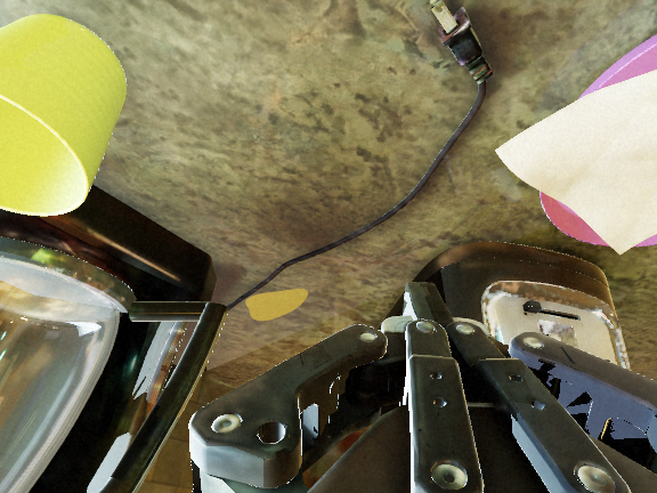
The camera depth at the yellow-green cup at (22, 94) is 17.4cm.
distance from the yellow-green cup at (22, 94) to the surface at (601, 161) is roughly 30.4cm
The distance between the lens and the surface at (387, 325) is 13.8cm.
The nearer to the camera, of the surface at (414, 312) and the surface at (489, 463), is the surface at (489, 463).
The range from the camera to the surface at (601, 161) is 24.9cm.
